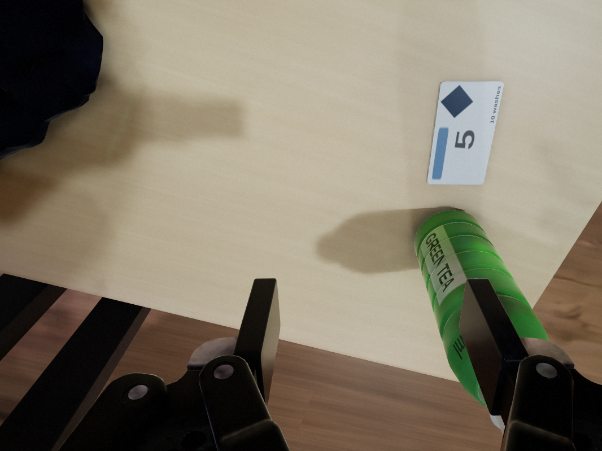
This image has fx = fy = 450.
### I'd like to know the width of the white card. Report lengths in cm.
In reality, the white card is 4.9 centimetres wide.

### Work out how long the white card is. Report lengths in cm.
Measured end to end, the white card is approximately 8.5 centimetres.

